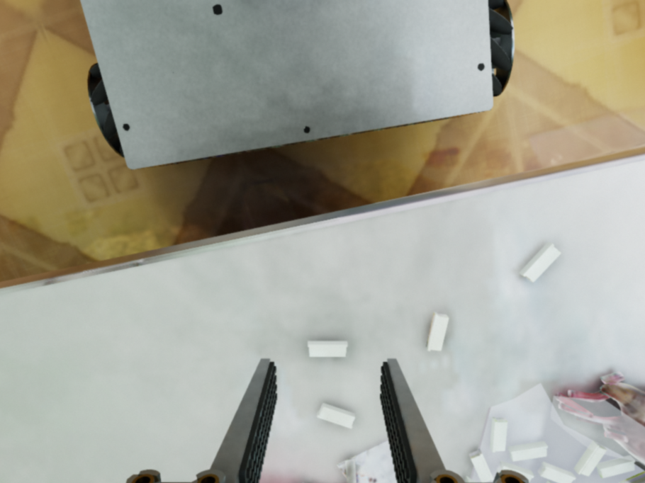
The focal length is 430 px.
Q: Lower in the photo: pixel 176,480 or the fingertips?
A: pixel 176,480
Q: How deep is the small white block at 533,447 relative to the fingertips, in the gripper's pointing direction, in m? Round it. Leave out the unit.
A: 0.04
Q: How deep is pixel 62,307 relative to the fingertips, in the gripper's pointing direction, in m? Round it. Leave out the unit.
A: 0.04
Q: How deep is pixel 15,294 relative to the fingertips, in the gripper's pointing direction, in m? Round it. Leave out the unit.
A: 0.04
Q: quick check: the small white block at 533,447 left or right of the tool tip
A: right
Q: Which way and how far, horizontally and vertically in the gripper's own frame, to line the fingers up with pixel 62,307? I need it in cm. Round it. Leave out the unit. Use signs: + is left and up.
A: 15, 2
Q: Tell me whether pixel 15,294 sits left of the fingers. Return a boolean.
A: true
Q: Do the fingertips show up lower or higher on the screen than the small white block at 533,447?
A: higher
